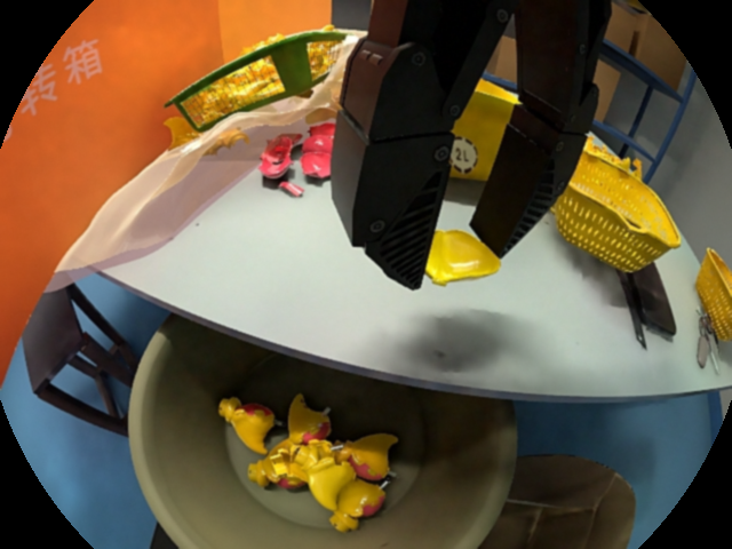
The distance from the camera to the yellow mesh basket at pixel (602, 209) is 16 cm.
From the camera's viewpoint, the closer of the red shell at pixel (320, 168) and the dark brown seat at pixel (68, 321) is the red shell.
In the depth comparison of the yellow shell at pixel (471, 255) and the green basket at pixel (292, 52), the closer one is the yellow shell.
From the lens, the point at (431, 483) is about 21 cm away.
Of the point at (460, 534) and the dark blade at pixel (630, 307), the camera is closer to the point at (460, 534).
